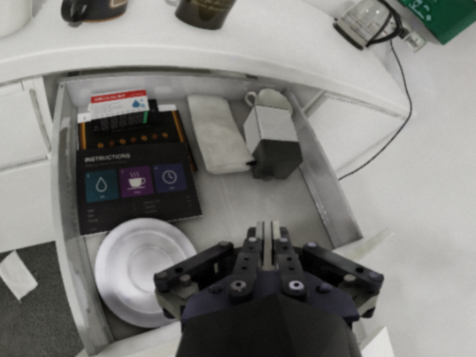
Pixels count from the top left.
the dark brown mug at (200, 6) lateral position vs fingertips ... 0.097 m to the left
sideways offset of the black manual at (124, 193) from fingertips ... 0.227 m to the left
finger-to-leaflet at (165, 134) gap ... 0.328 m
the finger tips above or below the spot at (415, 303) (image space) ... Above
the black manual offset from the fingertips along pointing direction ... 0.135 m
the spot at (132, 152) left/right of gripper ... Left
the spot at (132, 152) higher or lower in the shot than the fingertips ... Higher
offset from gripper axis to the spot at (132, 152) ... 0.233 m to the left, 0.060 m up
